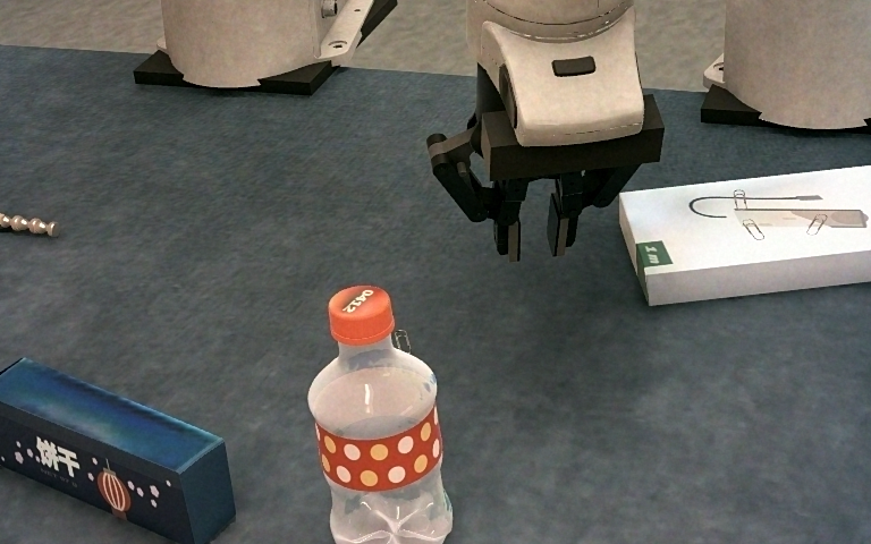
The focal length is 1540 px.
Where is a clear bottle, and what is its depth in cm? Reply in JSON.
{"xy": [354, 427], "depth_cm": 72.9}
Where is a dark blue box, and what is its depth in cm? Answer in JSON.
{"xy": [83, 425], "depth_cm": 83.4}
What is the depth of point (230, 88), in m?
1.326
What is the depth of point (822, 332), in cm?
93.8
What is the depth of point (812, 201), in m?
1.025
